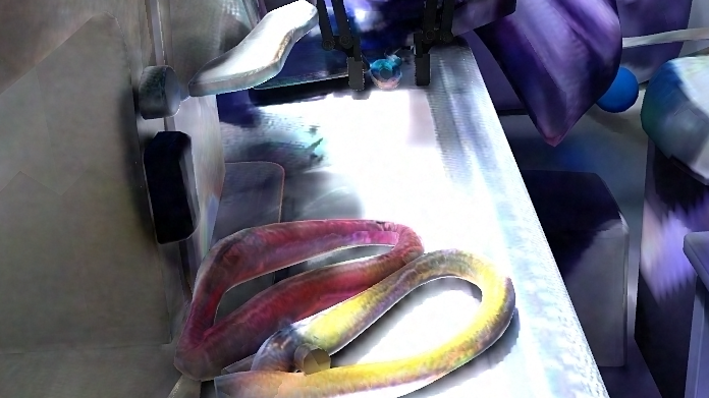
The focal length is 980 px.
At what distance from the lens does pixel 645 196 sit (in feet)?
4.733

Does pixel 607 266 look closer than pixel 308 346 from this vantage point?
No

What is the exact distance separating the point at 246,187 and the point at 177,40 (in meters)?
0.136

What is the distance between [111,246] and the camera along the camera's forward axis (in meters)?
0.346

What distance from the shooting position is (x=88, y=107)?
31.8 centimetres

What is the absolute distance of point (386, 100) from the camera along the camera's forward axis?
1.858 feet

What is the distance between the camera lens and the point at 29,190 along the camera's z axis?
33.4 cm

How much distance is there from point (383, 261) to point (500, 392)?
0.242ft

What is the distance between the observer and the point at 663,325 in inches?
55.01

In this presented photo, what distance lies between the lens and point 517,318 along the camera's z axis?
0.362 m

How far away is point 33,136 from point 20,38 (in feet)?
0.332

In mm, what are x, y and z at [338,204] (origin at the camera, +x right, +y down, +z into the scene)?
(-7, 2, 454)

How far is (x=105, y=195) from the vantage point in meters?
0.335

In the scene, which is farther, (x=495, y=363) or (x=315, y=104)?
(x=315, y=104)

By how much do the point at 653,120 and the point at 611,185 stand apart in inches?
32.48

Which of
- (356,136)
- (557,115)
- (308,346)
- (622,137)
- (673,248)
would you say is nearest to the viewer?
(308,346)

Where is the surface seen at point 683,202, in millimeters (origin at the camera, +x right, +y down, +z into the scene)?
(433, 4, 1269)
